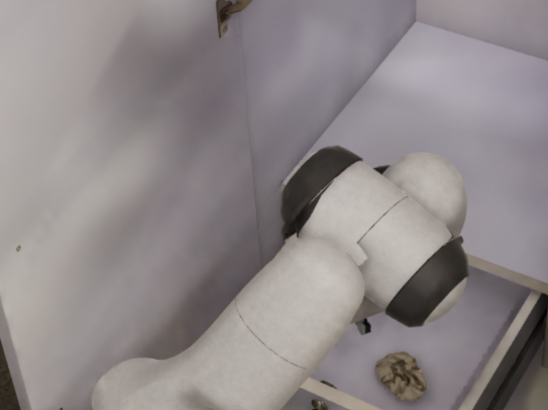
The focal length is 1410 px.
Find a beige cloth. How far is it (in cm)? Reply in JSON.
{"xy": [403, 384], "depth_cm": 214.2}
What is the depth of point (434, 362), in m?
2.205
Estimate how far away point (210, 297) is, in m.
2.192
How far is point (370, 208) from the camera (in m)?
1.450
